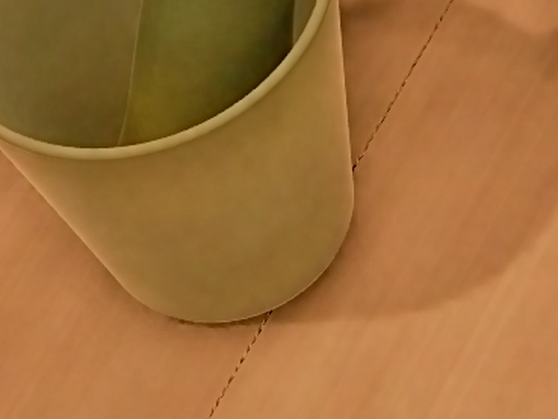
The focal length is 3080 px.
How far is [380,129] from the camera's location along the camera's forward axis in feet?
2.144

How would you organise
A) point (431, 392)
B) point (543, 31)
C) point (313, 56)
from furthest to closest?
point (543, 31), point (431, 392), point (313, 56)

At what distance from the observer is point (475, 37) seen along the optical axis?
0.661 metres

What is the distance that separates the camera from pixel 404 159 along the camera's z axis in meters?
0.648

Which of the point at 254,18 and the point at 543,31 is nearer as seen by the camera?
the point at 254,18

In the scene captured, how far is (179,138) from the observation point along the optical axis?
55.8 centimetres

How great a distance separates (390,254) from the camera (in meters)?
0.636

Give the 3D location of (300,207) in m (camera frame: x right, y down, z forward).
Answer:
(0.004, 0.000, 0.604)

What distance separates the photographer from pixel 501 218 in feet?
2.082

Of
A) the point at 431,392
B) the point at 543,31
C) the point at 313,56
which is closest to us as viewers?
the point at 313,56

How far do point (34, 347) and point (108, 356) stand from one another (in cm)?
1.7

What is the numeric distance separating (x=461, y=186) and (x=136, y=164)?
0.101 meters

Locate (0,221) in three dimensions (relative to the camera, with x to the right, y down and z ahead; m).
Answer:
(-0.060, 0.003, 0.662)

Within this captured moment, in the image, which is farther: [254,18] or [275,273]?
[275,273]

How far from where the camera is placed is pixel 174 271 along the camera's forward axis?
1.997ft

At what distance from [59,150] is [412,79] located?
11.9cm

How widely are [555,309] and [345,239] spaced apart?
4.8 cm

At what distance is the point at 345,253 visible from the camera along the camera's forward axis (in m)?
0.638

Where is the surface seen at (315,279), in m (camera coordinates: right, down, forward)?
(0.007, 0.014, 0.633)

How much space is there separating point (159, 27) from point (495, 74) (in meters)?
0.101

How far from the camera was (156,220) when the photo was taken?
0.586m

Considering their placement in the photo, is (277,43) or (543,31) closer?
(277,43)

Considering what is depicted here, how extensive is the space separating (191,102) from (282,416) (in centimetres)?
7.2
